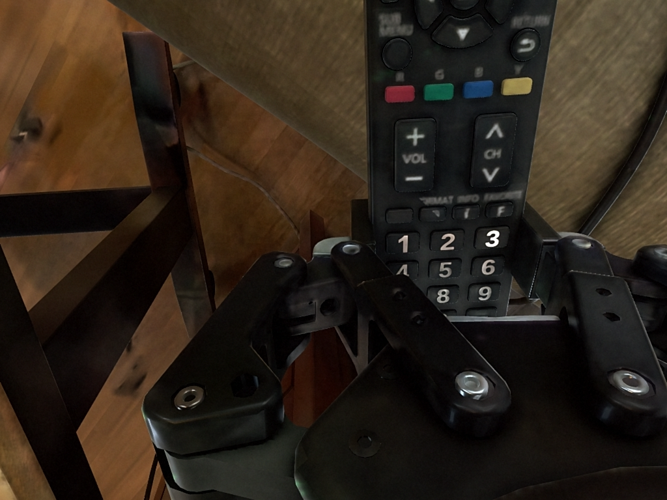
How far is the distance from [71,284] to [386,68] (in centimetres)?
47.3

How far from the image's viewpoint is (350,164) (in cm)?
28.8

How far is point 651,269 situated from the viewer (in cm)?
11.0

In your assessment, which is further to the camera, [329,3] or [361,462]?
[329,3]

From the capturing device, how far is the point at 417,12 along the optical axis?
4.32 inches

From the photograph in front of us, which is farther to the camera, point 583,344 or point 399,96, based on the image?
point 399,96

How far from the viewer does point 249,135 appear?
913 mm

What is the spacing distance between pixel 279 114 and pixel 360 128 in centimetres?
6.4

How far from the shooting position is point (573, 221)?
0.816 ft

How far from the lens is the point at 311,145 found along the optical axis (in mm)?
929

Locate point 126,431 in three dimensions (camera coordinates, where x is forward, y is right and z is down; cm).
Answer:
(124.5, -59.4, 52.1)

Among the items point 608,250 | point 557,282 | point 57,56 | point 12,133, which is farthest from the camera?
point 12,133

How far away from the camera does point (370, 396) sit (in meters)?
0.077

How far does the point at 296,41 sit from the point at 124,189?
0.734 metres

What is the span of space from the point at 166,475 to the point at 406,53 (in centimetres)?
11.2

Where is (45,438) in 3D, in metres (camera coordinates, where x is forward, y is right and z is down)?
(0.358, -0.237, 0.155)

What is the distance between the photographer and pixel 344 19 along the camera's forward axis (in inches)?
7.87

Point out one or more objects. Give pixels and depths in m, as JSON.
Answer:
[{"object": "black power cord", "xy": [627, 170], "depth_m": 0.220}]
